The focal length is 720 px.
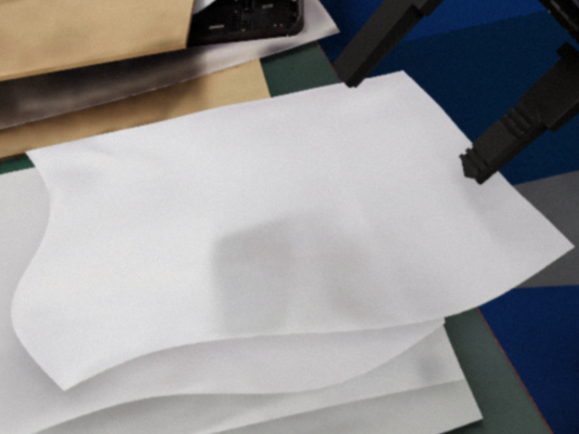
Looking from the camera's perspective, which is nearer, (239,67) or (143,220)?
(143,220)

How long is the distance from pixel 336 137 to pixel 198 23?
250mm

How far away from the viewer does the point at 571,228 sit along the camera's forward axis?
131.3 cm

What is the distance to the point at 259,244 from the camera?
347 millimetres

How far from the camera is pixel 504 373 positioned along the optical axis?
0.315 meters

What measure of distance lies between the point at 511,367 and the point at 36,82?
42.1 centimetres

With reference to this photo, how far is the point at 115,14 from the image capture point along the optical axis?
1.707 feet

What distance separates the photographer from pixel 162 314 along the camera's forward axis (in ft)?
1.051

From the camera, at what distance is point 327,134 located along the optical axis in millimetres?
403

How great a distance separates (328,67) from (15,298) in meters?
0.296

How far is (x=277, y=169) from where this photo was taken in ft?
1.263

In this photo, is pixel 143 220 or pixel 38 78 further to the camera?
pixel 38 78

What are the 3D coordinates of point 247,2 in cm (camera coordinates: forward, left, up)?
(61.3, 3.6, 18.3)

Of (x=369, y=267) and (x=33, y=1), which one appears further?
(x=33, y=1)

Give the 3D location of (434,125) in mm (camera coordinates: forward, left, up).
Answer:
(406, -81, 51)

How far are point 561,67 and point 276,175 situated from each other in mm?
146

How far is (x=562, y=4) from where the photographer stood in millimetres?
275
